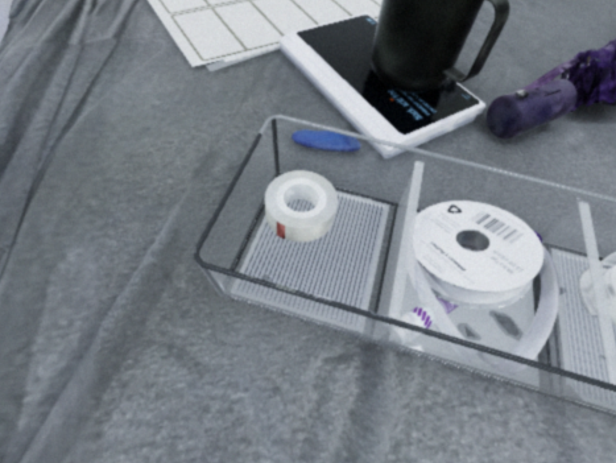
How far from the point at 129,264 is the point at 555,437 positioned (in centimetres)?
28.6

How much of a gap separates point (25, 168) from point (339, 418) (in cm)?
29.5

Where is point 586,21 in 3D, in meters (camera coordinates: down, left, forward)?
(-0.289, -0.384, 0.481)

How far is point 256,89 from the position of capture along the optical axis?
0.343m

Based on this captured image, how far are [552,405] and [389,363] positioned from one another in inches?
3.91

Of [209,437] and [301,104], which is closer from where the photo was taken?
[209,437]

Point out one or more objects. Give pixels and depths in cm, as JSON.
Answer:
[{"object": "black mug", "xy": [416, 60], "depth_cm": 29.9}, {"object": "white tape roll", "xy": [282, 194], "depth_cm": 25.1}, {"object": "large white ribbon spool", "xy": [455, 271], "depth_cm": 21.0}]

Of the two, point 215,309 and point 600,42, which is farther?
point 600,42

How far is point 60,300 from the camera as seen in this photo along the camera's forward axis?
0.221 meters

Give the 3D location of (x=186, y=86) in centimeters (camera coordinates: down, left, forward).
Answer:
(-14.5, 12.2, 34.9)

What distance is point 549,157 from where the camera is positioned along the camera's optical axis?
32.4cm

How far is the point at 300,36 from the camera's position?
38.1cm

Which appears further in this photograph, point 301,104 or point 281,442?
point 301,104

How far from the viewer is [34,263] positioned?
0.233 meters

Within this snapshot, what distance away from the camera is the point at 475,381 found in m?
0.209

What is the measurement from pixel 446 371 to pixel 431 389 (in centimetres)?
1.5

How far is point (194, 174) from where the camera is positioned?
0.931 ft

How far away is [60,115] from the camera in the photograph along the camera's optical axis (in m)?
0.313
